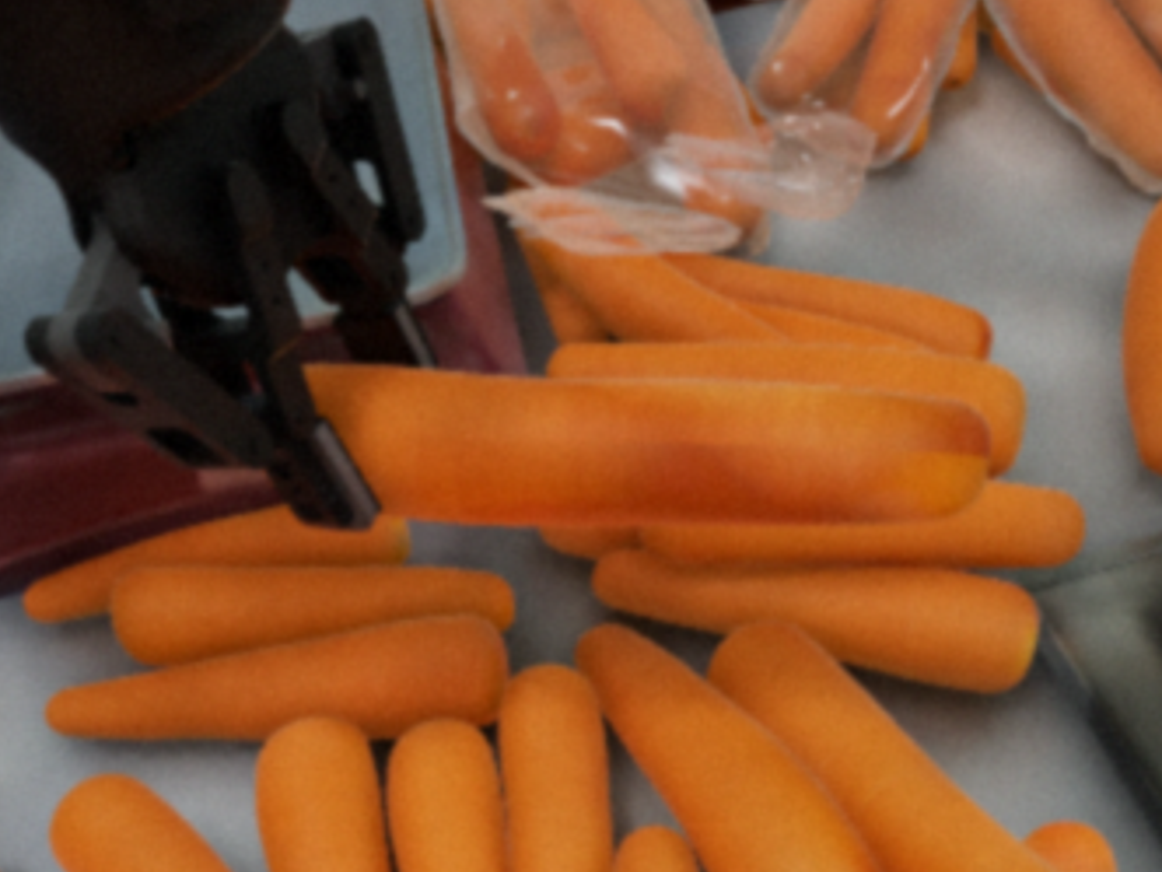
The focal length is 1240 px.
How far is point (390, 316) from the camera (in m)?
0.35
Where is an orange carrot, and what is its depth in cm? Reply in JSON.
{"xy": [684, 478], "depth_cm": 31.3}
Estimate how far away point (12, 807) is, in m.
0.50
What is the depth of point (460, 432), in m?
0.33
